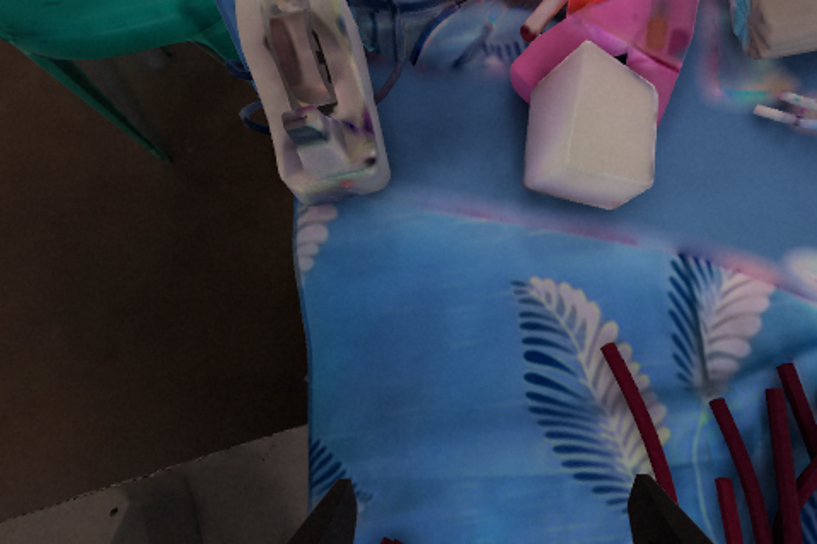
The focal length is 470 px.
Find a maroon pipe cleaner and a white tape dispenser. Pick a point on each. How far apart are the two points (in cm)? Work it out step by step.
Maroon pipe cleaner: at (792, 538), depth: about 20.4 cm
White tape dispenser: at (304, 14), depth: about 21.8 cm
Difference in the image plane: about 32.2 cm
Depth difference = 21.8 - 20.4 = 1.4 cm
Straight-line distance = sqrt(difference in the image plane^2 + depth difference^2) = sqrt(32.2^2 + 1.4^2) = 32.2 cm
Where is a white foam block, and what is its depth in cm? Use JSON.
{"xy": [585, 156], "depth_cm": 19.6}
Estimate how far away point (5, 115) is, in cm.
109.0
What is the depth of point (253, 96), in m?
1.06
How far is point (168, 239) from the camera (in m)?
1.03
